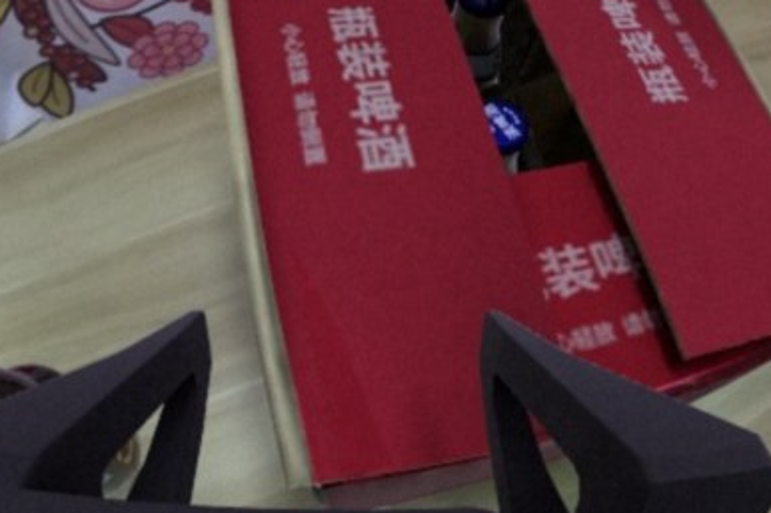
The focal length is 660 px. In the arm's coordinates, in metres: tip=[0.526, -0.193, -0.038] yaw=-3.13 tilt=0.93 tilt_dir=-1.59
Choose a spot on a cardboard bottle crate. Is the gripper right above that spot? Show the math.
Cardboard bottle crate: at (698, 236)
Spot straight below the gripper: (340, 390)
Error right in the image ≈ 0.125 m
Error up in the image ≈ 0.049 m
Image right, in the arm's axes = (cos(yaw), sin(yaw)) = (cos(-3.13), sin(-3.13)) = (-1.000, -0.012)
Image up, in the arm's axes = (-sin(yaw), cos(yaw)) = (0.012, -1.000)
Move = error right × image right + error up × image up = 0.125 × (-1.000, -0.012) + 0.049 × (0.012, -1.000) = (-0.124, -0.051) m
Goal = tip + move = (0.526, -0.193) + (-0.124, -0.051) = (0.402, -0.244) m
Length of the move = √((-0.124)² + (-0.051)²) = 0.134 m
Lined up (within 0.02 m)? 0.134 ≥ 0.02, so no
